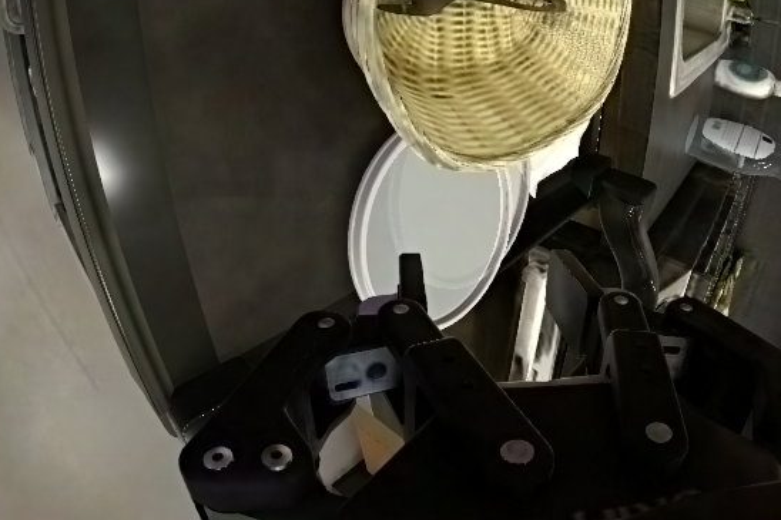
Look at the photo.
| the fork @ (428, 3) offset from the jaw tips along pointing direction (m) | 0.085 |
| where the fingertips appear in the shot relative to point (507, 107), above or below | below |
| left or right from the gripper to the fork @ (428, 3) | left |
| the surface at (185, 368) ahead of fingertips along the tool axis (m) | 0.011 |
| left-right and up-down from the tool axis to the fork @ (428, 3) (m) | left by 0.015, up by 0.100 |
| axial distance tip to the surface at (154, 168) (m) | 0.005 |
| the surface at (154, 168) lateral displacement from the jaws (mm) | left by 118 |
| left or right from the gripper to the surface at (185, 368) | left |
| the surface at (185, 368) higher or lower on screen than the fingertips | lower |
